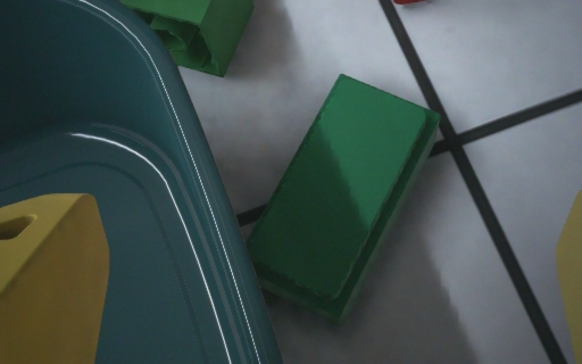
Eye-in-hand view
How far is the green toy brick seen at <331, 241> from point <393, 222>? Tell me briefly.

The distance from the green toy brick seen at <331, 241> to point <393, 222> is 2.9 centimetres.

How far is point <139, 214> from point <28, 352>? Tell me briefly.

The distance from point <139, 214> to point <28, 352> is 14.2 centimetres.

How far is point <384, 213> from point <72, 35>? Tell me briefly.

The distance from point <384, 213> to point <72, 35> is 9.3 centimetres.

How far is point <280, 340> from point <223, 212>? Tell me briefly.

The distance from point <280, 340> to point <223, 212> is 6.9 centimetres.

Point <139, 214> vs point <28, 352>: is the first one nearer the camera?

nope

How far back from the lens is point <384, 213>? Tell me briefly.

In camera coordinates, point <384, 213> has a depth of 18.3 centimetres.

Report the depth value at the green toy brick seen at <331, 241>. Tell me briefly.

The green toy brick seen at <331, 241> sits 17.7 centimetres from the camera.

